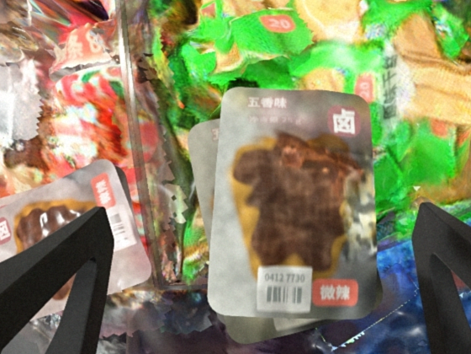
1. How far left or right should I steer the arm to line up with the snack packet @ (19, 97)?
left 15.0 centimetres
2. How far in front of the end effector tip, along its axis, is the green packet @ (252, 41)?
~14.5 centimetres
3. Suppose you drive the end effector forward by 30 centimetres. Would you still come up short of the snack packet @ (19, 97)?
no
4. lateral offset of the green packet @ (252, 41) from the gripper fingers?
left 0.4 centimetres
